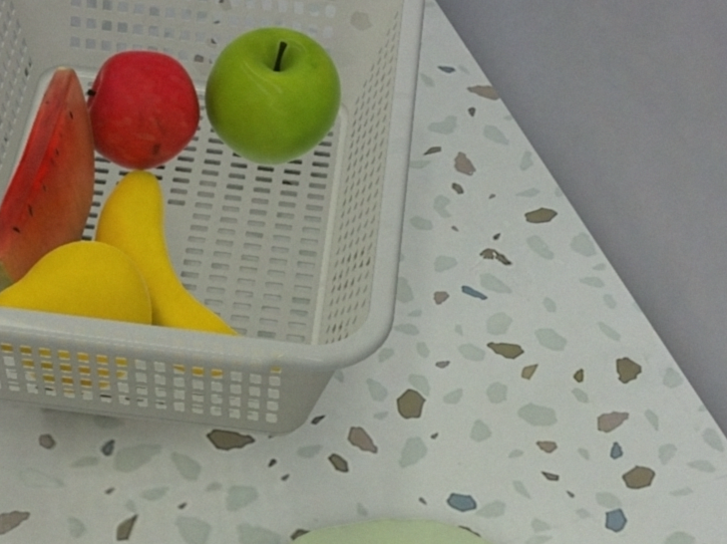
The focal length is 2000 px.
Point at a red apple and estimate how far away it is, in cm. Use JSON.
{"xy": [135, 110], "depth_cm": 114.1}
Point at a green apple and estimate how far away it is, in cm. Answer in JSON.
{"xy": [294, 92], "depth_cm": 114.5}
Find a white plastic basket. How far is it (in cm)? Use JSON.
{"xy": [298, 362], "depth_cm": 96.2}
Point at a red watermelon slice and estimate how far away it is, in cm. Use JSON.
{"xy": [55, 179], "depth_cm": 110.3}
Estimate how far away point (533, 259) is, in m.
1.173
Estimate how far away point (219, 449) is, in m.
1.057
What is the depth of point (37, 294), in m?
1.007
